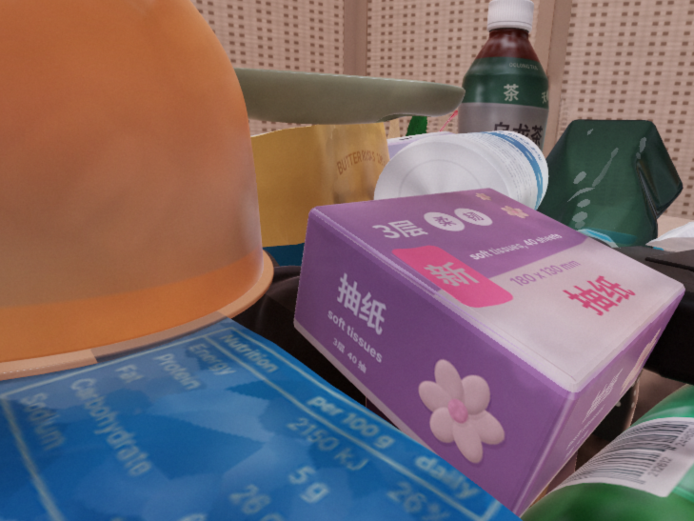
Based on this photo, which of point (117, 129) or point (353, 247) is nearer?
point (117, 129)

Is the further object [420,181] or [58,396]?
[420,181]

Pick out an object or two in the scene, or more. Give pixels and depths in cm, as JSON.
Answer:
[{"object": "lint roller", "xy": [327, 105], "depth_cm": 11.0}]

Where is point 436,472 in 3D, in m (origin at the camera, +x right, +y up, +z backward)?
(0.010, -0.023, -0.047)

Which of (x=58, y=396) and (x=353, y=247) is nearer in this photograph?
(x=58, y=396)

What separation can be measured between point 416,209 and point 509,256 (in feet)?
0.08

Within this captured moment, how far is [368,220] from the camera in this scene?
91 millimetres

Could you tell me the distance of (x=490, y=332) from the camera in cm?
6.3

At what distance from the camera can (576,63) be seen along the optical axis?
91.0 cm

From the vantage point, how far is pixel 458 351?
0.222ft

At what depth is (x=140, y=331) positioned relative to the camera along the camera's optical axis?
6.8 cm

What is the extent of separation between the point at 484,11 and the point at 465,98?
858 millimetres

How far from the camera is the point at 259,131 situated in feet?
3.91

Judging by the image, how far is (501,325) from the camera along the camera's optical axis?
0.06 metres

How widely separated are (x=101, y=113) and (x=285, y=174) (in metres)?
0.08

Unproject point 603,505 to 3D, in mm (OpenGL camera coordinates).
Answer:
(43, -40, -68)

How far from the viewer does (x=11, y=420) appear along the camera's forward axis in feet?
0.18

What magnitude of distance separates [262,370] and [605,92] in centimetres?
108.0
